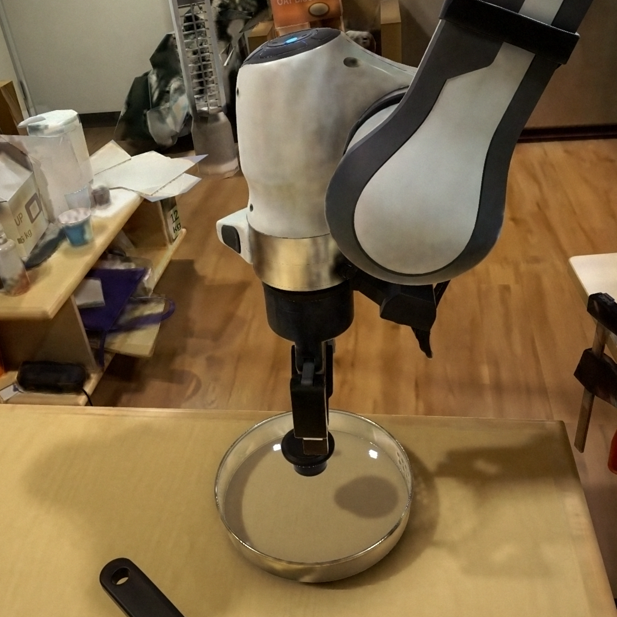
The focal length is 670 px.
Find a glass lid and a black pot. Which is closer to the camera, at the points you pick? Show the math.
Glass lid: at (260, 479), depth ~ 68.1 cm
Black pot: at (148, 605), depth ~ 52.7 cm
Compare the depths: 52.7 < 68.1
Closer: black pot
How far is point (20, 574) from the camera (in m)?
0.676
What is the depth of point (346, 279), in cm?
51.2
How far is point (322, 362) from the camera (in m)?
0.547
